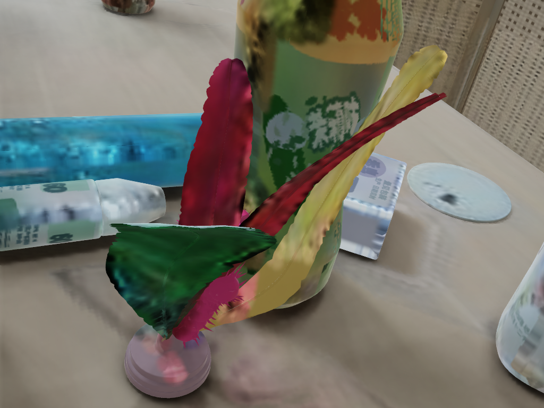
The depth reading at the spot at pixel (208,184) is 204 mm.
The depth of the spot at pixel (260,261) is 267 mm.
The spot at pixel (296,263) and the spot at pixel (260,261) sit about 57 mm from each other.
